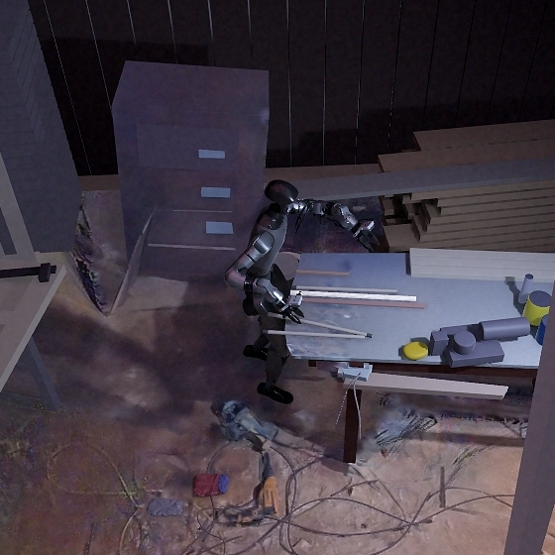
the purple-grey machine seen at column 464, row 353 camera depth - 2.8 m.
the white lath seen at column 370, row 296 camera depth - 3.1 m.
the dusty-pink strip seen at column 418, row 306 camera depth - 3.0 m.
the long dark bar clamp seen at column 1, row 274 camera depth - 2.9 m.
the spot at pixel column 433, row 284 camera depth - 3.1 m.
the spot at pixel column 536, row 283 camera depth - 3.1 m.
